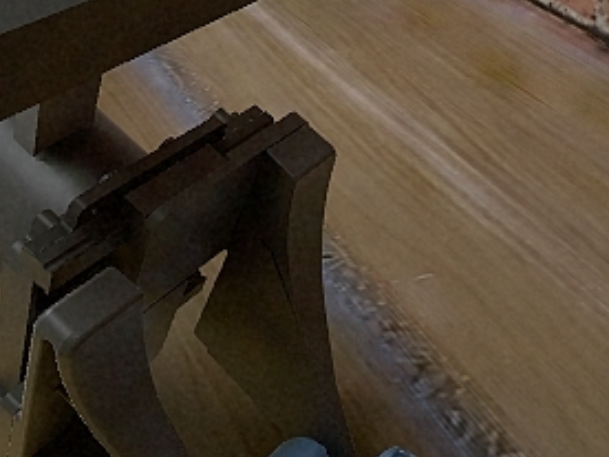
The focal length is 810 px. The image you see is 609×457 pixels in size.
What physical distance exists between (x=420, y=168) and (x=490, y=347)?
136 mm

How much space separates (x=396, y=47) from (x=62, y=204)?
1.269 ft

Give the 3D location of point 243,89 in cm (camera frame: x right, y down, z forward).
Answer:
(-3.9, -9.0, 52.6)

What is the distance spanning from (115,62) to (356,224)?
0.757 feet

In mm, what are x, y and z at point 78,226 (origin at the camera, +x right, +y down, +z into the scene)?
(-52, -1, 197)

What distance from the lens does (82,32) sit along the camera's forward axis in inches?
6.67

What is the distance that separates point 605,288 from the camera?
0.36 meters

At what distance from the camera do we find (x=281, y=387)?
0.890ft

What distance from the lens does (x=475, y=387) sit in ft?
1.04

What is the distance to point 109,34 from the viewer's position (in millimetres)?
177

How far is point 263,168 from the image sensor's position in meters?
0.23

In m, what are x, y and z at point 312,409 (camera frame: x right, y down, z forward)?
(0.003, 0.057, 0.265)

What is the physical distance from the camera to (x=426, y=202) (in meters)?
0.42

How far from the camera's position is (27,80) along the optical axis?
6.60 inches

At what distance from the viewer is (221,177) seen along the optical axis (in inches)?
8.22
